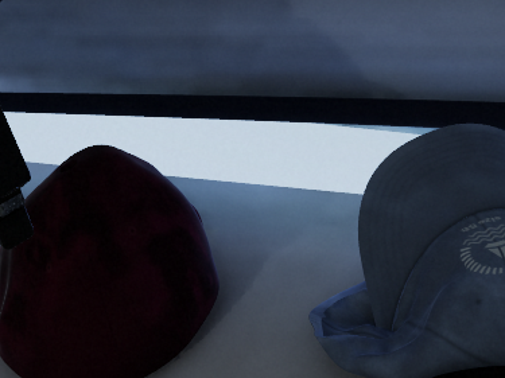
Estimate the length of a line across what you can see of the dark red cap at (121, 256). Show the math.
Actual size: about 17.7 cm
Edge pixels: (10, 368), (183, 195)
Apparent size = sqrt((183 - 10)^2 + (368 - 195)^2) = 245 px
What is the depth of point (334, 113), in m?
0.789
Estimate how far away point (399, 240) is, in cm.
63.4
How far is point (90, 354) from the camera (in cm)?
65.1
